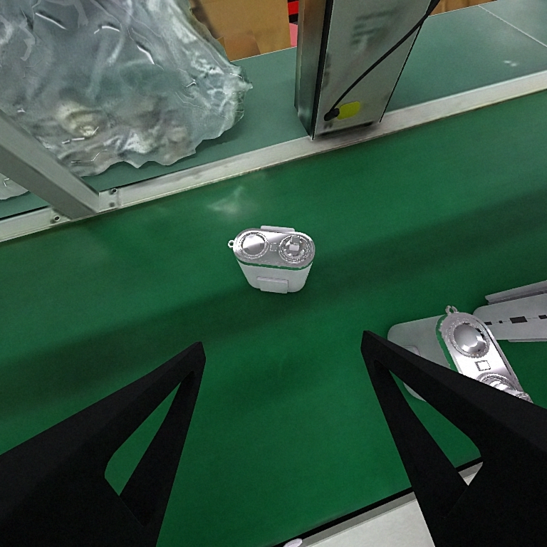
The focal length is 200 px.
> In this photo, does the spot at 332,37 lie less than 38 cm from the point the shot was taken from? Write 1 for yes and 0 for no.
1
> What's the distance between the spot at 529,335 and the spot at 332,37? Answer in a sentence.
They're about 35.9 cm apart.
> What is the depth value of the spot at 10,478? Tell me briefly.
Somewhere near 3.8 cm.
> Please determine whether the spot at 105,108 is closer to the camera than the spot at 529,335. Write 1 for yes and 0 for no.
0
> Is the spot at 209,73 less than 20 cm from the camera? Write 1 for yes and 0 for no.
0
